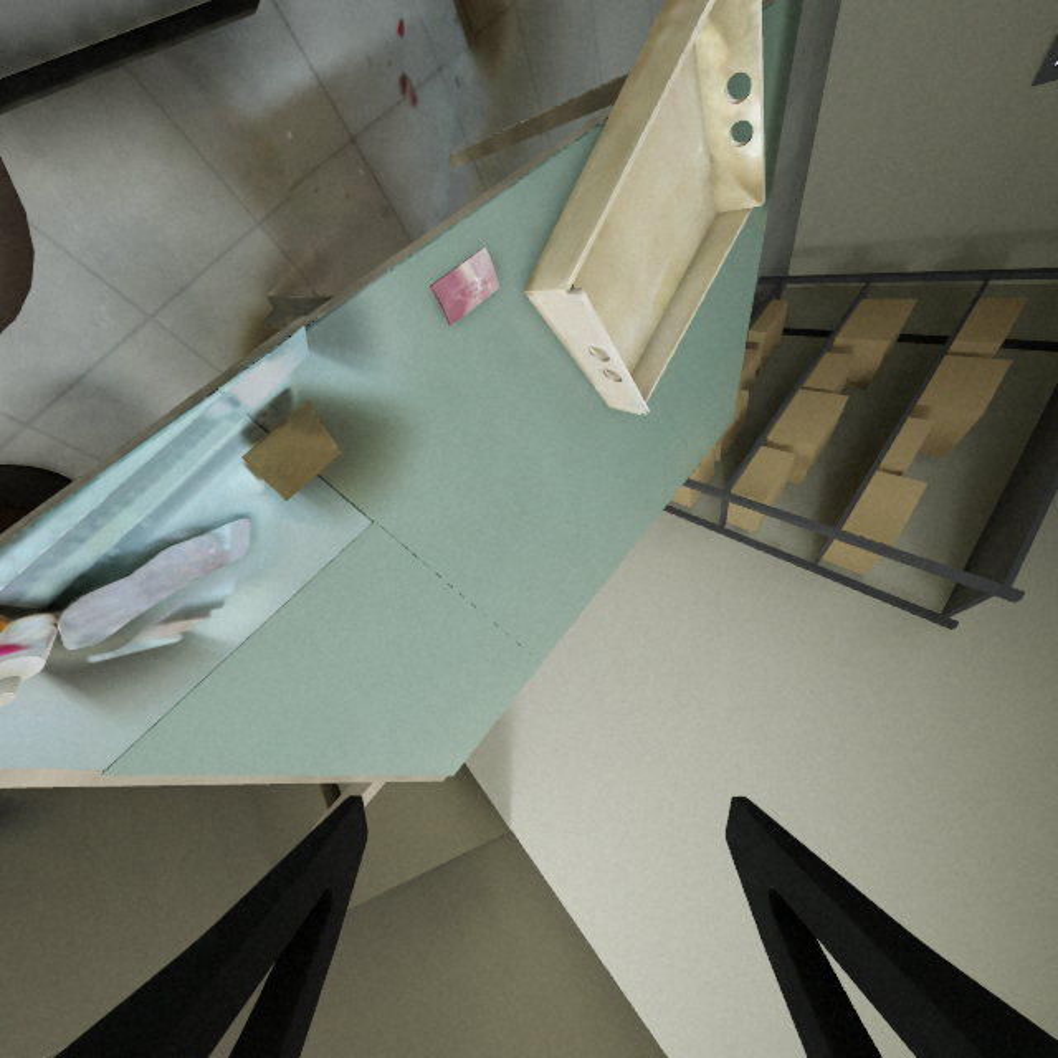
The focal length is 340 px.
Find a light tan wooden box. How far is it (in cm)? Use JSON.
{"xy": [619, 329], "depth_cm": 44.6}
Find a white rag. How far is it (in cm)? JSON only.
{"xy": [121, 604], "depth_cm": 21.8}
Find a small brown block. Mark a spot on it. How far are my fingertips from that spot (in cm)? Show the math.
Where the fingertips would meet: pixel (546, 811), depth ≈ 8.4 cm
Small brown block: pixel (285, 453), depth ≈ 25.7 cm
Ahead = object depth − fingertip depth = 25.7 − 8.4 = 17.3 cm
Right of the fingertips ≈ -19.0 cm
Down from the fingertips ≈ -12.8 cm
Total distance = √(ahead² + right² + down²) = √(17.3² + (-19.0)² + (-12.8)²) = 28.7 cm
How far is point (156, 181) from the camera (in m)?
0.629
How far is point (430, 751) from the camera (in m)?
0.584
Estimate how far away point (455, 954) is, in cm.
106.1
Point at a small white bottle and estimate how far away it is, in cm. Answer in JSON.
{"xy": [30, 642], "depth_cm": 18.8}
